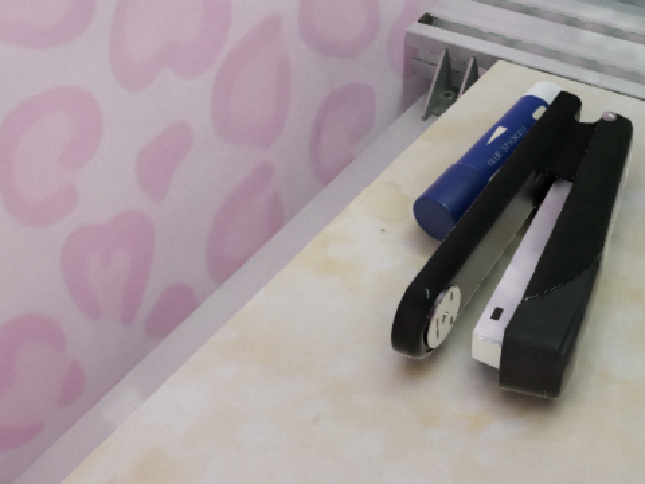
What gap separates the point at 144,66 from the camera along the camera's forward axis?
0.50 metres

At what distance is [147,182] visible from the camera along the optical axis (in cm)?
52.5

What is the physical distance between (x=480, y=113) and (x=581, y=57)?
0.218ft

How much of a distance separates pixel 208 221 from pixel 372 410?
158 millimetres

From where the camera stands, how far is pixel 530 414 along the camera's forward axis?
1.430 feet

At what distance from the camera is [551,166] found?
49.4cm

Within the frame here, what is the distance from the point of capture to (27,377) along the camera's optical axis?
505 millimetres

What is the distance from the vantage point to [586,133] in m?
0.51

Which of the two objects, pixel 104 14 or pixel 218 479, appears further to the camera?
pixel 104 14

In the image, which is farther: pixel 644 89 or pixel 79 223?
pixel 644 89

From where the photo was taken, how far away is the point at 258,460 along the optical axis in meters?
0.44

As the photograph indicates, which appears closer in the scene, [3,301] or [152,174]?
[3,301]

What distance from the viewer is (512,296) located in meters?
0.45

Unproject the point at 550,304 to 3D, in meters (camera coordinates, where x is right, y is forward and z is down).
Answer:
(0.086, 0.436, 0.024)

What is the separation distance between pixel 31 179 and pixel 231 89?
0.12 m

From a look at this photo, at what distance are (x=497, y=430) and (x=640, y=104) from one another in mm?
204

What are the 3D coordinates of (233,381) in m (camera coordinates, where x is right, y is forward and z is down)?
(-0.037, 0.473, 0.057)
